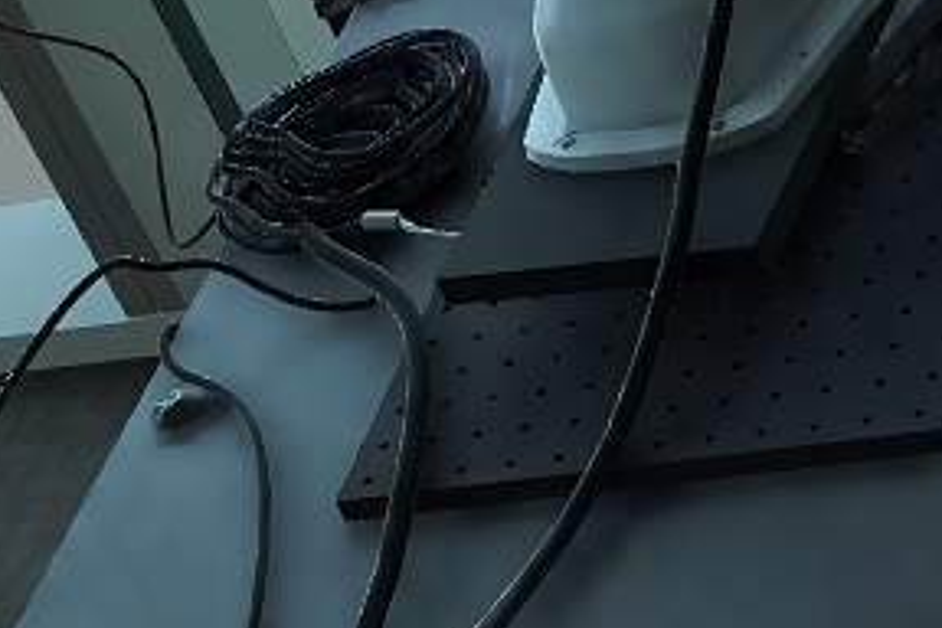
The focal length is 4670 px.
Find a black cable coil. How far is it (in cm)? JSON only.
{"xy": [354, 89], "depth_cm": 250.8}
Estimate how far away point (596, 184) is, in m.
2.226
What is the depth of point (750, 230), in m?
2.134
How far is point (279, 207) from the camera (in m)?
2.457
